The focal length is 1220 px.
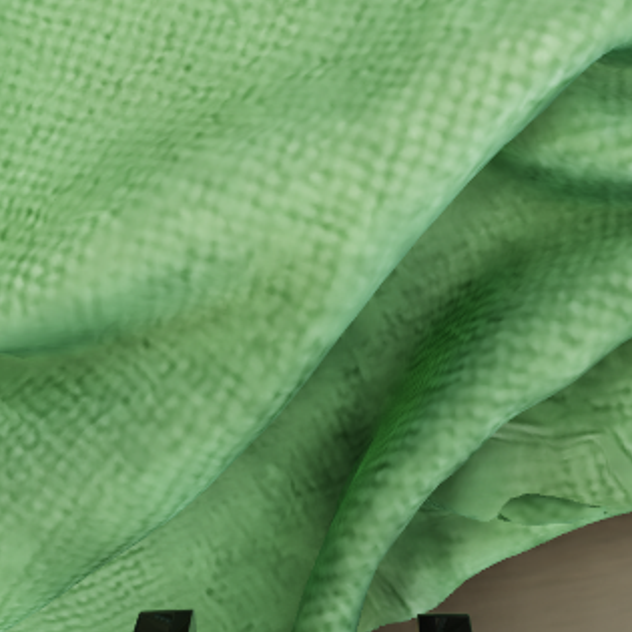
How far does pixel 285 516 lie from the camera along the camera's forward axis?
17.7 cm

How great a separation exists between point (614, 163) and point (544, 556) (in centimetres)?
7.1

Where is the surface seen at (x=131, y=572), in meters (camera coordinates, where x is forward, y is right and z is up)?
(0.181, -0.027, -0.038)

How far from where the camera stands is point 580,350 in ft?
0.45

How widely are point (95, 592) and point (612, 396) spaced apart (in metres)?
0.08

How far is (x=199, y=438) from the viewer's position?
0.14m

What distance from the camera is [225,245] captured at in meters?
0.13

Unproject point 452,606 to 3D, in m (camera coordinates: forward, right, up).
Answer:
(0.185, 0.021, -0.044)

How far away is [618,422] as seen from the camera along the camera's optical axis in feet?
0.51

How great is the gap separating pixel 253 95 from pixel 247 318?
0.03 m

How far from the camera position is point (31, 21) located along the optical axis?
0.15 m

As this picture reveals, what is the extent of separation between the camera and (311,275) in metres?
0.13

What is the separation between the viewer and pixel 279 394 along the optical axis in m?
0.14

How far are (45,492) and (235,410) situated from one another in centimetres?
2.5

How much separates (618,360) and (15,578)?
0.260 ft

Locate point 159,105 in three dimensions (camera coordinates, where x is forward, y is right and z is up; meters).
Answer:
(0.142, -0.018, 0.024)

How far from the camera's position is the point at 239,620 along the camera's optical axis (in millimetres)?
184
